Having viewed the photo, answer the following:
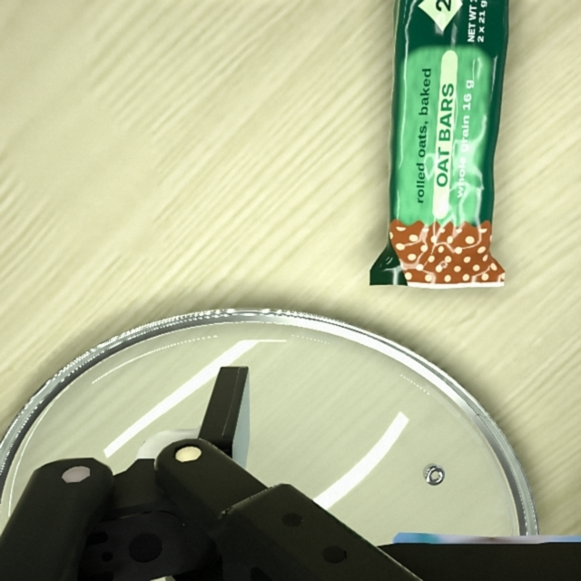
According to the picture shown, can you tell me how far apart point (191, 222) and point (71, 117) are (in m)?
0.07

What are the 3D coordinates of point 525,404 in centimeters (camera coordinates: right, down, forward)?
(11.1, 5.4, 29.6)

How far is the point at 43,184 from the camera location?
0.27 m

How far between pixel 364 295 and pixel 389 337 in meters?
0.02

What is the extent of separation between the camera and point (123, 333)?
0.27 m

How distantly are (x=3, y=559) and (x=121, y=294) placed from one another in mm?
205

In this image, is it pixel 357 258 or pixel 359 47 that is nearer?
pixel 359 47

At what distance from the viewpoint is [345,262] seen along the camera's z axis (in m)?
0.28

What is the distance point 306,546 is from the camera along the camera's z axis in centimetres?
8.3

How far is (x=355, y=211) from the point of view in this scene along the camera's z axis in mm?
271

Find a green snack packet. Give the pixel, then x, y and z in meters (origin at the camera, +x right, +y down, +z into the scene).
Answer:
[431, 59], at (0.052, -0.085, 0.230)

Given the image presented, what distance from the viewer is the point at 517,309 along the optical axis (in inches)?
11.10

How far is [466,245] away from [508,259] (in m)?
0.04

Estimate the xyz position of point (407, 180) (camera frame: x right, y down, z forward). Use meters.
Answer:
(0.046, -0.043, 0.245)

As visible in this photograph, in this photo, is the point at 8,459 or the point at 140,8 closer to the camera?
the point at 140,8

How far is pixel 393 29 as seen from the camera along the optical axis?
240 millimetres

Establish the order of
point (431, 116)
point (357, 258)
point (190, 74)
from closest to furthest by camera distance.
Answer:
point (431, 116), point (190, 74), point (357, 258)

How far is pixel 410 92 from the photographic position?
0.768ft
